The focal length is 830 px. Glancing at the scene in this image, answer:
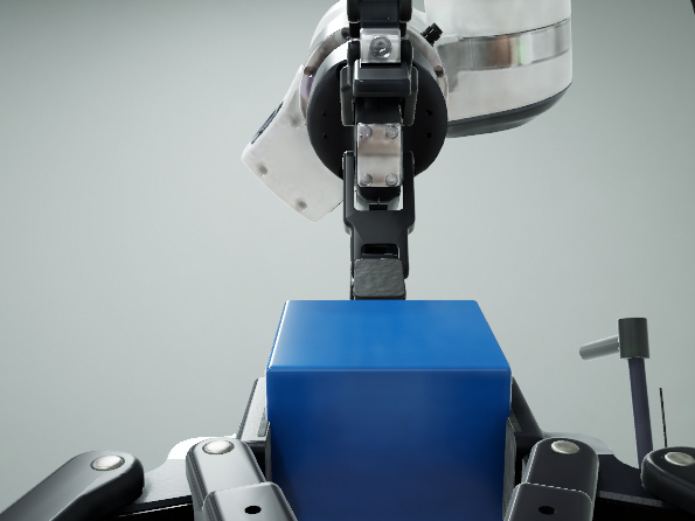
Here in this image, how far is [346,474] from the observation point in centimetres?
16.9

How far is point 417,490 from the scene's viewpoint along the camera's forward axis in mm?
170

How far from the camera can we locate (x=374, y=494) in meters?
0.17

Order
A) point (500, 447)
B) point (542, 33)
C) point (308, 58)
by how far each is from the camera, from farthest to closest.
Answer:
point (542, 33), point (308, 58), point (500, 447)

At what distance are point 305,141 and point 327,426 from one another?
352 millimetres

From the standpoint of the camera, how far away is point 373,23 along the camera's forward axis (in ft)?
1.13

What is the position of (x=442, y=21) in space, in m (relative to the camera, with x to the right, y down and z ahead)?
(0.061, -0.154, 0.538)

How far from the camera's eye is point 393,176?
39.2 cm

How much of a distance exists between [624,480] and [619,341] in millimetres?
1292

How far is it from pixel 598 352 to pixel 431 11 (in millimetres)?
1068

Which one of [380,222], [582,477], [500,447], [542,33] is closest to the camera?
[582,477]

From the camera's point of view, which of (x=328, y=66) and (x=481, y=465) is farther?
(x=328, y=66)

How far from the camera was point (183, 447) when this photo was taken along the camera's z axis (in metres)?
0.16

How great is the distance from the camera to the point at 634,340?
1.35 metres

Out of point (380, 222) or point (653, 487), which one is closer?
point (653, 487)

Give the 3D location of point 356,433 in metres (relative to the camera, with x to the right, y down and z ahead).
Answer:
(0.002, 0.035, 0.167)

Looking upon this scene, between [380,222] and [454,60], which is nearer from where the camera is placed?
[380,222]

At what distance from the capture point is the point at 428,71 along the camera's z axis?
16.85 inches

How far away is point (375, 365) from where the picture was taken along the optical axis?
0.17m

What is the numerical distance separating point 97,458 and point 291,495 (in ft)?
0.14

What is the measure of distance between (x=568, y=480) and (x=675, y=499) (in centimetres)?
1.8

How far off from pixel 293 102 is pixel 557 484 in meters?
0.38

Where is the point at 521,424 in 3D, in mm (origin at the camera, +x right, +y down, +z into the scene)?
(34, 32, 163)
